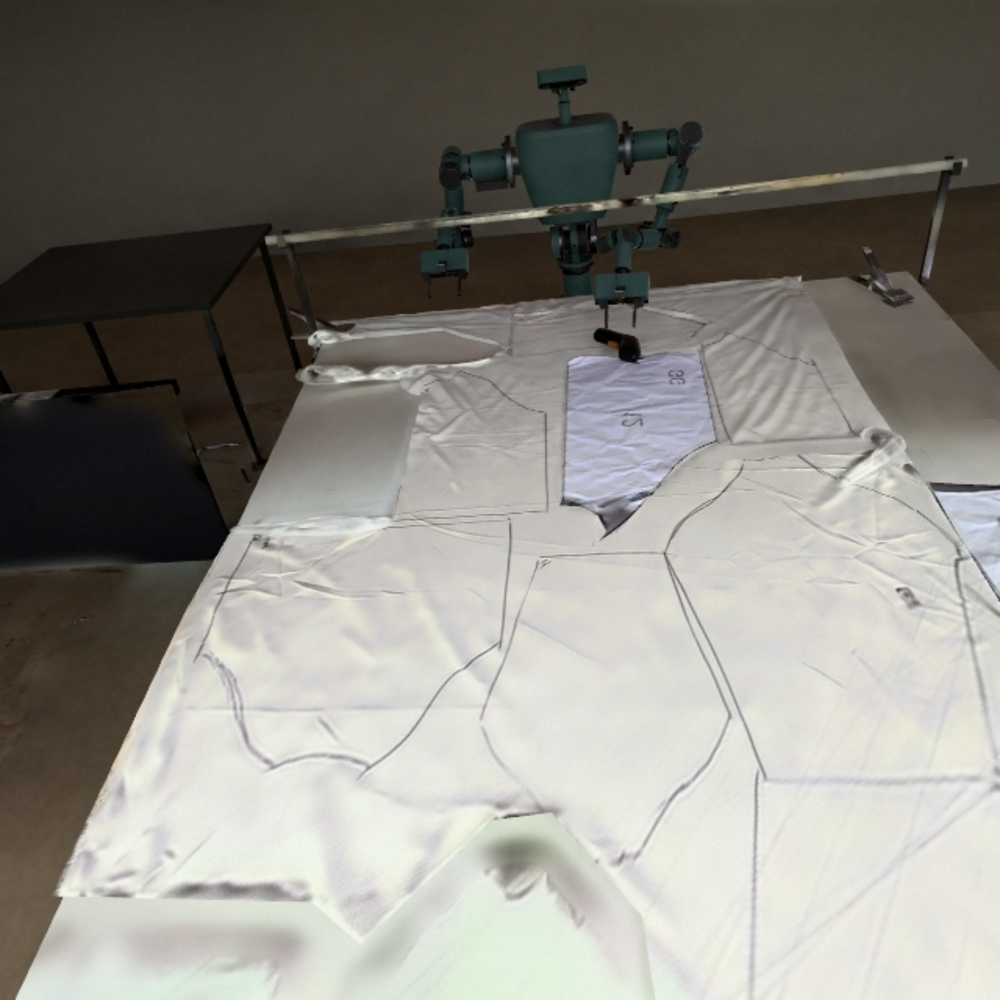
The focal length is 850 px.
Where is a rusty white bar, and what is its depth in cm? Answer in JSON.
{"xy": [802, 183], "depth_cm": 241.7}
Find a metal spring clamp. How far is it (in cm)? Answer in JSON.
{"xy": [872, 282], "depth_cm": 257.1}
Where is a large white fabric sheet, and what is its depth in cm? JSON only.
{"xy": [316, 735], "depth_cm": 144.9}
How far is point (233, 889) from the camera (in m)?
1.236
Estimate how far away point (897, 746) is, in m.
1.293
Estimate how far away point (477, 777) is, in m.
1.340
